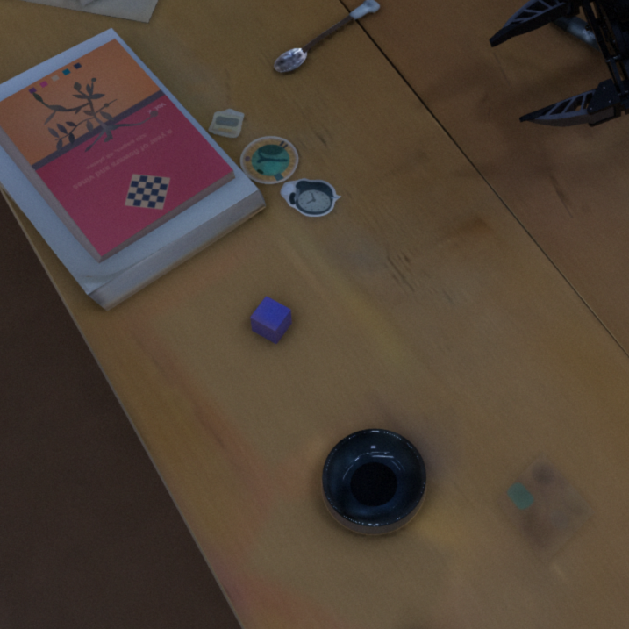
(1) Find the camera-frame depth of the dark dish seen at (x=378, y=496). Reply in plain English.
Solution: Looking through the camera, the dark dish seen at (x=378, y=496) is about 1.12 metres away.
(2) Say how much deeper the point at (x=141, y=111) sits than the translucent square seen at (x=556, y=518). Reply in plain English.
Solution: The depth gap between the translucent square seen at (x=556, y=518) and the farther point at (x=141, y=111) is 0.18 metres.
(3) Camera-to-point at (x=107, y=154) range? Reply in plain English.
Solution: The camera is separated from the point at (x=107, y=154) by 1.26 metres.
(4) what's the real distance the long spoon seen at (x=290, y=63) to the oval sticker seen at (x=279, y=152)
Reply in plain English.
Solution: The straight-line distance between the long spoon seen at (x=290, y=63) and the oval sticker seen at (x=279, y=152) is 0.12 metres.
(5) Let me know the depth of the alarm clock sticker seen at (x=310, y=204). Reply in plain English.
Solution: The camera is separated from the alarm clock sticker seen at (x=310, y=204) by 1.29 metres.
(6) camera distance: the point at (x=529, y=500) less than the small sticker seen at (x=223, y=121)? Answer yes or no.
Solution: yes
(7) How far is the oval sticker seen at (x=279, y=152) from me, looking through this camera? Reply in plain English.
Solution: The oval sticker seen at (x=279, y=152) lies at roughly 1.32 metres from the camera.
